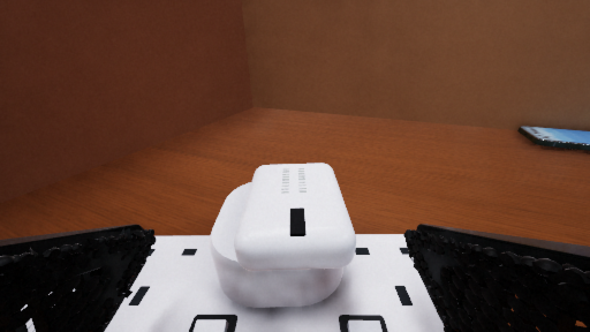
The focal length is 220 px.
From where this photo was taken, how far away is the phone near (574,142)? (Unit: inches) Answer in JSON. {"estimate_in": 11}
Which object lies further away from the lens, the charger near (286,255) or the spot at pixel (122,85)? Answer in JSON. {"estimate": "spot at pixel (122,85)"}
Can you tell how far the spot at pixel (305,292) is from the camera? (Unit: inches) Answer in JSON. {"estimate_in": 3}
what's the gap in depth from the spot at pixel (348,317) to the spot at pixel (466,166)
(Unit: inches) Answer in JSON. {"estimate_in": 6}
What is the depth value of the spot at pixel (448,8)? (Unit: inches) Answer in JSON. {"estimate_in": 12}
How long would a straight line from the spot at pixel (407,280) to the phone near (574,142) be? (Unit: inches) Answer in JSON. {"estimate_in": 13}
